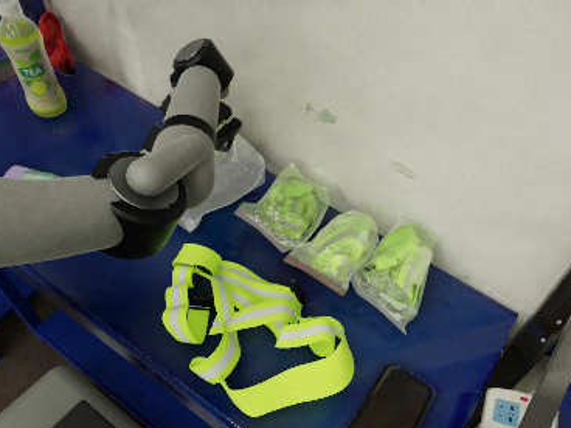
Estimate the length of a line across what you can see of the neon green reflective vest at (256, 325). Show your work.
Actual size: about 18.2 cm
Edge pixels: (210, 382), (293, 280)
Size in the image = sqrt((293 - 210)^2 + (382 - 280)^2) = 132 px
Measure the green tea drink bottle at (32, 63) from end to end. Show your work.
Actual size: about 19.8 cm
Edge pixels: (10, 15), (56, 116)
Size in the image = sqrt((56 - 10)^2 + (116 - 15)^2) = 111 px
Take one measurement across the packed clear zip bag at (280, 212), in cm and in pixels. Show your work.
Actual size: about 11.9 cm
Edge pixels: (263, 234), (308, 180)
Size in the image = sqrt((308 - 263)^2 + (234 - 180)^2) = 70 px
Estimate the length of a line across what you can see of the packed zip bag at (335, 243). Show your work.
Actual size: about 13.2 cm
Edge pixels: (314, 277), (357, 211)
Size in the image = sqrt((357 - 314)^2 + (277 - 211)^2) = 79 px
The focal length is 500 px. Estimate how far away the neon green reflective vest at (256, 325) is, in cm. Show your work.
Depth = focal length * actual size / size in the image = 500 * 18.2 / 132 = 68.9 cm
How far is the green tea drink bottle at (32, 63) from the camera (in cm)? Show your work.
Depth = focal length * actual size / size in the image = 500 * 19.8 / 111 = 89.2 cm
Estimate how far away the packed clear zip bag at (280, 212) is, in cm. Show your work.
Depth = focal length * actual size / size in the image = 500 * 11.9 / 70 = 85.0 cm
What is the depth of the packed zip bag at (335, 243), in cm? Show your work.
Depth = focal length * actual size / size in the image = 500 * 13.2 / 79 = 83.5 cm
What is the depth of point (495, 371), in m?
0.977
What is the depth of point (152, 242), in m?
0.472
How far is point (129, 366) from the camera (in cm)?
136.4
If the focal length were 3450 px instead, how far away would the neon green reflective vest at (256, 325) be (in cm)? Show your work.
Depth = focal length * actual size / size in the image = 3450 * 18.2 / 132 = 475.7 cm
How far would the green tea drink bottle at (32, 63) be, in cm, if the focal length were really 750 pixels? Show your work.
Depth = focal length * actual size / size in the image = 750 * 19.8 / 111 = 133.8 cm
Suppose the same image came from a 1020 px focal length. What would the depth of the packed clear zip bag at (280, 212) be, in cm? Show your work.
Depth = focal length * actual size / size in the image = 1020 * 11.9 / 70 = 173.4 cm
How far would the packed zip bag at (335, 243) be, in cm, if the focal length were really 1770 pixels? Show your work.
Depth = focal length * actual size / size in the image = 1770 * 13.2 / 79 = 295.7 cm
